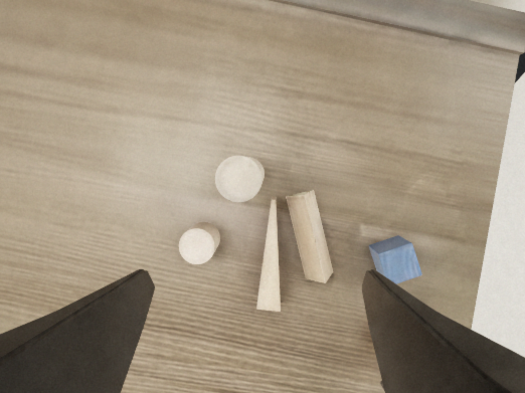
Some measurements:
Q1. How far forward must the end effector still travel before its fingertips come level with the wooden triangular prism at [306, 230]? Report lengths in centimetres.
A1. 12.0 cm

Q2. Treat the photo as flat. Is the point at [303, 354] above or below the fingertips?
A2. below

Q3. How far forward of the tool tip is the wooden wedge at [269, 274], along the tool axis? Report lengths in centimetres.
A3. 8.8 cm

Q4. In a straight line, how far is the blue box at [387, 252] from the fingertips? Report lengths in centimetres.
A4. 18.8 cm

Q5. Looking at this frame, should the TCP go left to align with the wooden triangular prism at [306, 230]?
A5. no

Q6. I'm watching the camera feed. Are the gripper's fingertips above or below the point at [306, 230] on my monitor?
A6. below

